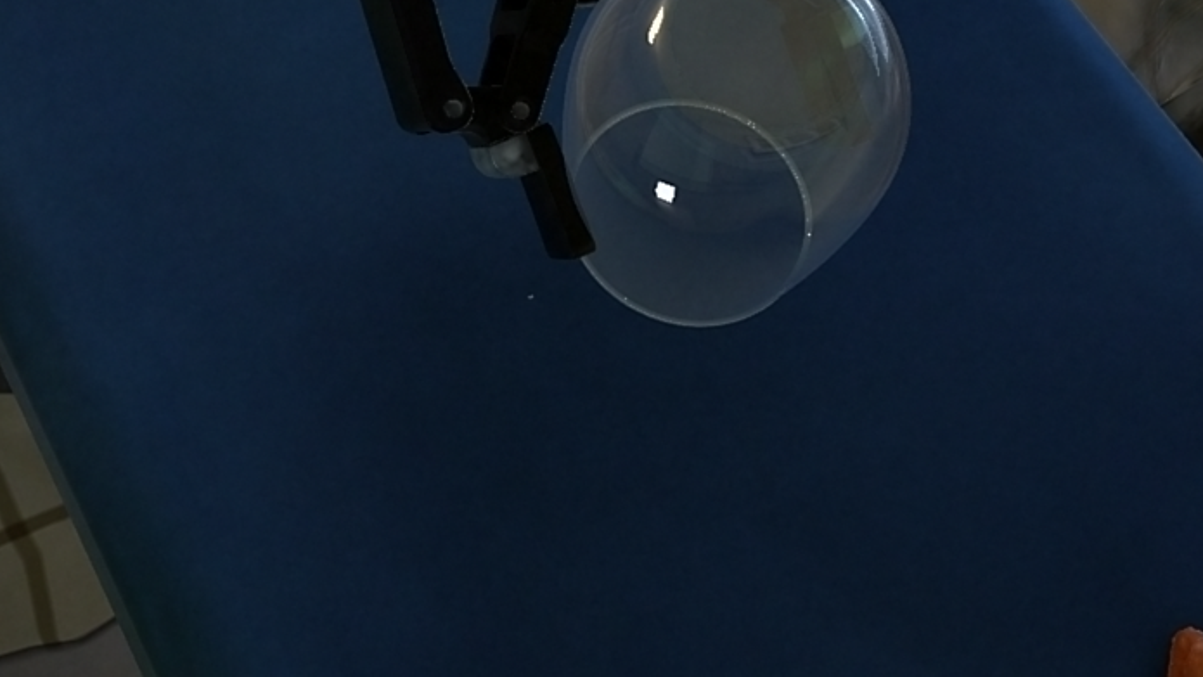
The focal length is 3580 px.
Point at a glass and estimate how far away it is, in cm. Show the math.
Position in the image: (776, 108)
Edge pixels: (562, 128), (908, 128)
Size in pixels = 908 - 562 = 346 px
Actual size ~ 9.0 cm
Distance = focal length * actual size / size in pixels = 3580 * 9.0 / 346 = 93.1 cm
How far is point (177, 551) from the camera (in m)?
1.002
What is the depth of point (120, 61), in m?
1.135
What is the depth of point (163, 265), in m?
1.075
